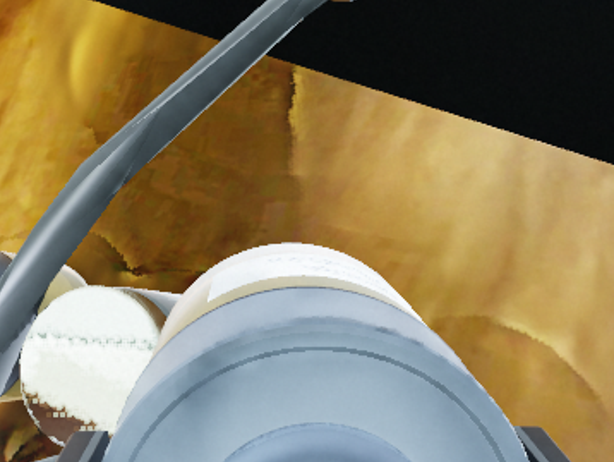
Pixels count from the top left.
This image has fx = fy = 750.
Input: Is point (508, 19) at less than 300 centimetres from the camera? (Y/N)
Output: Y
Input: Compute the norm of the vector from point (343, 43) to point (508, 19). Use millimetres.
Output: Around 239 millimetres.
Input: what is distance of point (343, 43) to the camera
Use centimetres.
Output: I'd say 114.3 centimetres.
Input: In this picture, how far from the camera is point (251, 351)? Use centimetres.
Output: About 12.7 centimetres from the camera.
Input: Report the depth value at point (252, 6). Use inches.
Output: Roughly 46.7 inches from the viewpoint.
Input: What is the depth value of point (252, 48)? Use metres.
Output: 0.093 metres.
